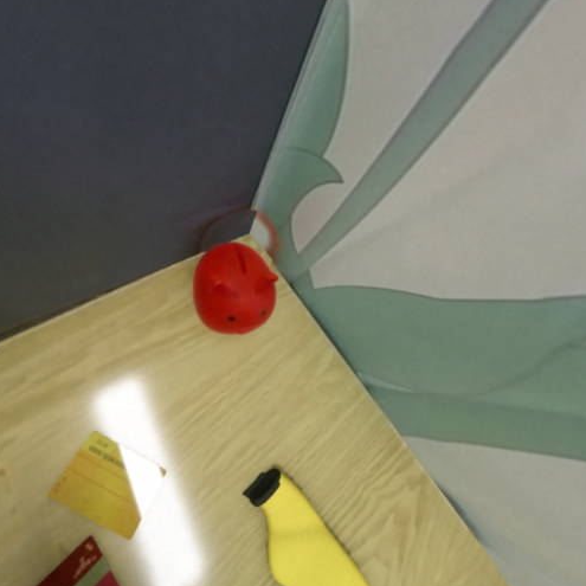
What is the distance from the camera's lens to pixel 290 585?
10.29 inches

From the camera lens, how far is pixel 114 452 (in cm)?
23.0

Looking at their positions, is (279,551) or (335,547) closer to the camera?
(279,551)

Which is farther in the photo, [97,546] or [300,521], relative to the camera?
[300,521]

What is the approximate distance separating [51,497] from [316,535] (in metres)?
0.260

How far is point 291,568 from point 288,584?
0.012 m

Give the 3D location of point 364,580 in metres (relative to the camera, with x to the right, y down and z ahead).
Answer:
(0.057, 0.287, 0.287)

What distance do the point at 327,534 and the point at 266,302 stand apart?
251 millimetres

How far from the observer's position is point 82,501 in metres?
0.210

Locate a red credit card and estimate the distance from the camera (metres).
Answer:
(82, 581), 0.198 metres

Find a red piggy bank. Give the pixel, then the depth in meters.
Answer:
(234, 288), 0.249 meters

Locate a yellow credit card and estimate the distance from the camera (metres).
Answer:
(87, 489), 0.213 metres

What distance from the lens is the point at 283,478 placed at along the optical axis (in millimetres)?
283

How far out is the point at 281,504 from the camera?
0.895 ft

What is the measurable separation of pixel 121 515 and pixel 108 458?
0.162ft

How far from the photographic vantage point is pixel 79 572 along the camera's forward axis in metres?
0.199

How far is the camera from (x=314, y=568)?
27.0 centimetres

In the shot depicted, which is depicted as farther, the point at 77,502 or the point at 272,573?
the point at 272,573

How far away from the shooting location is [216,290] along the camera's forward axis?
0.246 metres

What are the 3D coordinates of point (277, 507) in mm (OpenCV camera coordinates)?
(-28, 220, 271)
